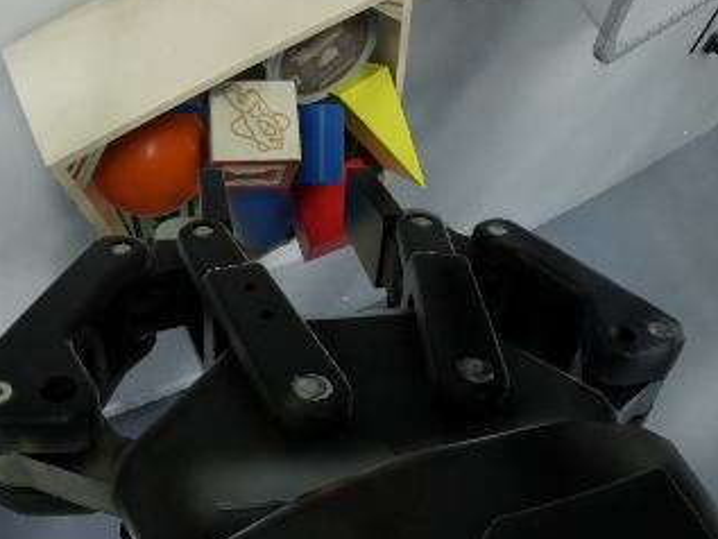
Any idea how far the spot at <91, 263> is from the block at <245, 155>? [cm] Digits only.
8.4

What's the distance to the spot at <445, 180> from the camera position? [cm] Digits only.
53.4

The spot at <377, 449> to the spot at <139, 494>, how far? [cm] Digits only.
3.3

